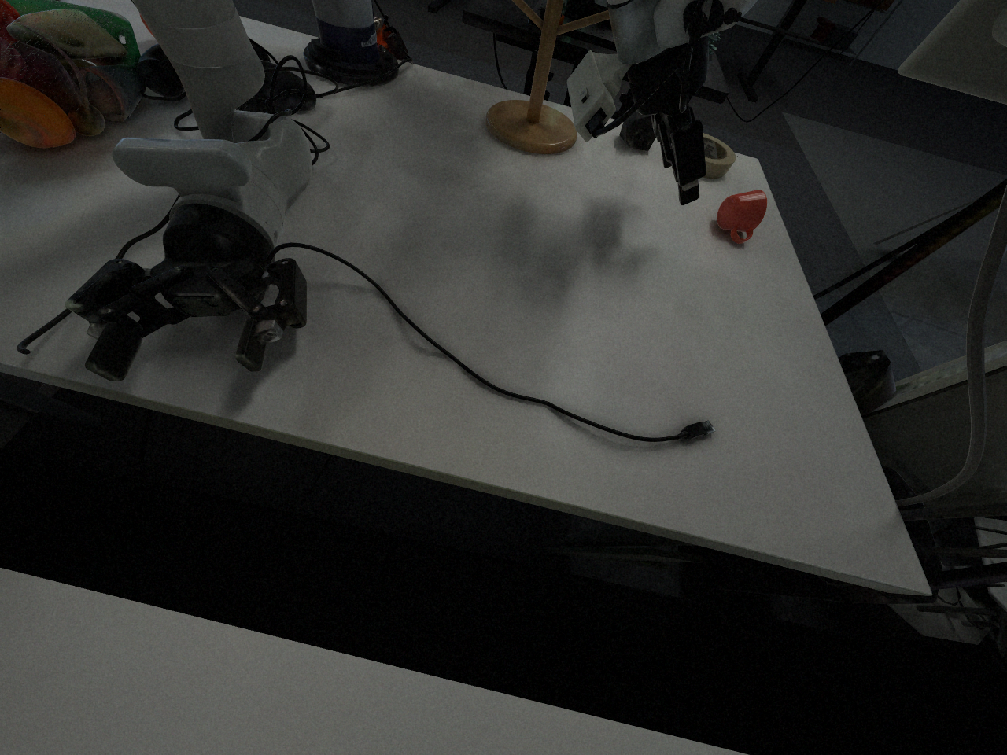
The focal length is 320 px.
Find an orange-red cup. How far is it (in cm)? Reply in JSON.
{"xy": [753, 209], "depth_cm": 46.9}
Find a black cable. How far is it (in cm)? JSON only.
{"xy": [699, 427], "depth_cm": 31.2}
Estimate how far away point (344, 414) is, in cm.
27.8
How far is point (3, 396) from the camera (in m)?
0.715
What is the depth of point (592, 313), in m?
0.380
